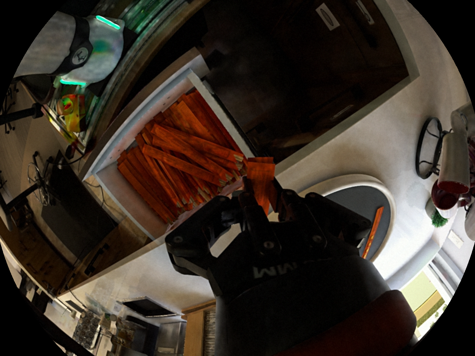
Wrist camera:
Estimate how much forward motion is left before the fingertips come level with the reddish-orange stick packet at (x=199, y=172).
21.8 cm

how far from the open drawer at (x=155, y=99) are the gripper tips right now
25.5 cm

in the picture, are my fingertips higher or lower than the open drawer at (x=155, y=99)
Lower

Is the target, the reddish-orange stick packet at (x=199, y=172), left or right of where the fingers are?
Left

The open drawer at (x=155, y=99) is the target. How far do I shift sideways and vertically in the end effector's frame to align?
16.6 cm left; 10.5 cm up

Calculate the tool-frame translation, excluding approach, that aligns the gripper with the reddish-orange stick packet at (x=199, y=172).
9.7 cm left; 6.7 cm down

